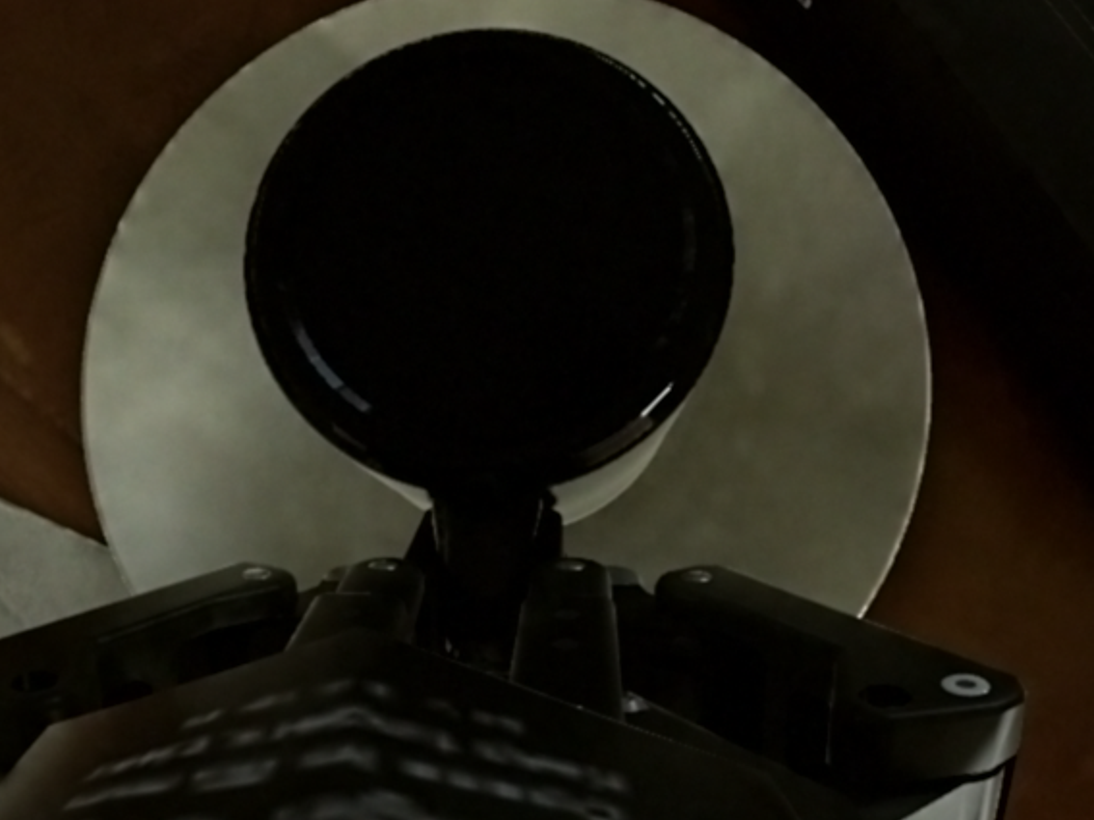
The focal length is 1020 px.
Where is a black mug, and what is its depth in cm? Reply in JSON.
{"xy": [464, 334], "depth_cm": 15.7}
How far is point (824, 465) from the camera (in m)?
0.255
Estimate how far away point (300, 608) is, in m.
0.144
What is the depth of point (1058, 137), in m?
0.223
